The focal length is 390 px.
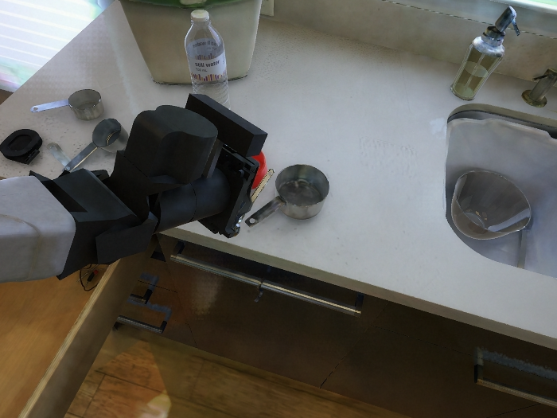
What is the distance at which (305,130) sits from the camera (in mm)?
757

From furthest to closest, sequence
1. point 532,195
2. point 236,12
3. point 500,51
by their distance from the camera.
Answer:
point 532,195, point 500,51, point 236,12

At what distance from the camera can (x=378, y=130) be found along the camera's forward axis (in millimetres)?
771

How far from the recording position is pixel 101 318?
64.1cm

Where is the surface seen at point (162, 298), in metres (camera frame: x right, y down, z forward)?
(-0.288, 0.222, 0.984)

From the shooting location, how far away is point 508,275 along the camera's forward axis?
60.6 centimetres

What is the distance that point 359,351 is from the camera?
88.1cm

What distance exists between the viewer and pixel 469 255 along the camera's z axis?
0.62 m

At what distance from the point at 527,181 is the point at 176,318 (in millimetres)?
963

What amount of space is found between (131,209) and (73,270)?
70mm

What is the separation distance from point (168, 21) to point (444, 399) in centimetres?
105.0

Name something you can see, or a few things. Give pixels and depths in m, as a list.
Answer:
- small steel measuring cup [87, 104]: 0.755 m
- water bottle [204, 47]: 0.623 m
- cabinet [418, 373]: 0.884 m
- bowl [475, 188]: 0.925 m
- large steel measuring cup [294, 181]: 0.679 m

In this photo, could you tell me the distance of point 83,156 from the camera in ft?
2.17

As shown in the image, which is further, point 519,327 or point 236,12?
point 236,12

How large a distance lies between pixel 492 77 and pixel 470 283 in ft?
1.83

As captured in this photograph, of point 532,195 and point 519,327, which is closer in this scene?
point 519,327

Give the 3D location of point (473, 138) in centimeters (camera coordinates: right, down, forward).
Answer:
(43.8, -15.7, 87.2)

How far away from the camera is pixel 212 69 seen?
656mm
